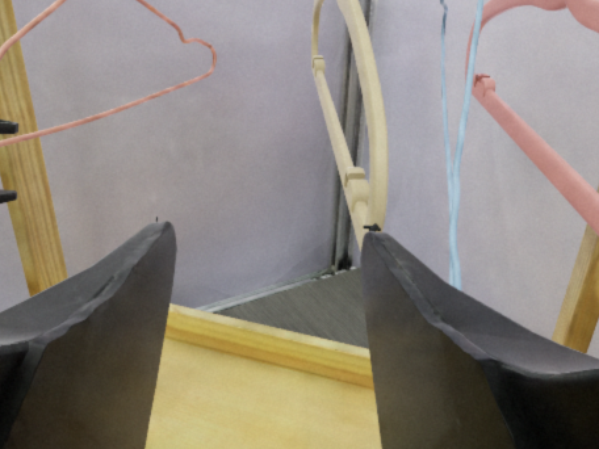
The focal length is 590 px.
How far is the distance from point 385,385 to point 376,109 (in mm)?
166

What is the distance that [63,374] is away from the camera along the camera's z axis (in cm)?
7.7

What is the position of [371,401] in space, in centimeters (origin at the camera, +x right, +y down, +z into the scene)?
(8.4, 21.0, 70.4)

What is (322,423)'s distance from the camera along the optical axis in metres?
0.671

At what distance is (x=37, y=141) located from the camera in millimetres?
584

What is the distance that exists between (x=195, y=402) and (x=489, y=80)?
47.1 cm

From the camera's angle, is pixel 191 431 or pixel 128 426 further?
pixel 191 431

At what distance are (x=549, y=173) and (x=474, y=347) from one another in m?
0.345

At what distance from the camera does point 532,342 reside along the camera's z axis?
85 millimetres

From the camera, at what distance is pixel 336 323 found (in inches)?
32.77

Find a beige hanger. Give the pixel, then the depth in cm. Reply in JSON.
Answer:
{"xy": [359, 205], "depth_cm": 31.3}

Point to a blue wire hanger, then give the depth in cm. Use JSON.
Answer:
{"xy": [455, 278], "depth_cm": 26.8}

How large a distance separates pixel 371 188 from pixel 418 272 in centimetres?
15.2

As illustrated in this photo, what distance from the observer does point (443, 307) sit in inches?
3.89

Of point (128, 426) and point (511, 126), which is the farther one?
point (511, 126)

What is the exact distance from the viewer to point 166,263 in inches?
5.54

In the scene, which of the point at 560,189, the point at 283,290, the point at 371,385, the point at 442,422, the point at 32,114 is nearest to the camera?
the point at 442,422

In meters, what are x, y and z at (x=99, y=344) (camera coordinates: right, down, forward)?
(-0.032, 0.019, 0.092)

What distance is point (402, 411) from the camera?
11.1cm
